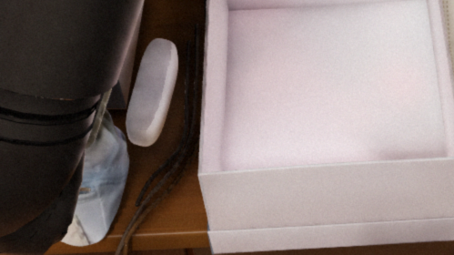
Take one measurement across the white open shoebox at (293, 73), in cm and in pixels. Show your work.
Physical size ≈ 20.5 cm
Endpoints: (203, 79), (452, 65)
Size in the image = √((452 − 203)² + (79 − 65)²) = 249 px
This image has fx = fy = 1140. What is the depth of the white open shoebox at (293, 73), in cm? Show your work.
Depth = focal length × physical size ÷ size in the image = 1140 × 20.5 ÷ 249 = 93.9 cm
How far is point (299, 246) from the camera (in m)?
0.917
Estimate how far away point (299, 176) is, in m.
0.850
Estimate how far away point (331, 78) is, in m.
1.036
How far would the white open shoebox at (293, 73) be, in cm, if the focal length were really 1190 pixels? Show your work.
Depth = focal length × physical size ÷ size in the image = 1190 × 20.5 ÷ 249 = 98.0 cm
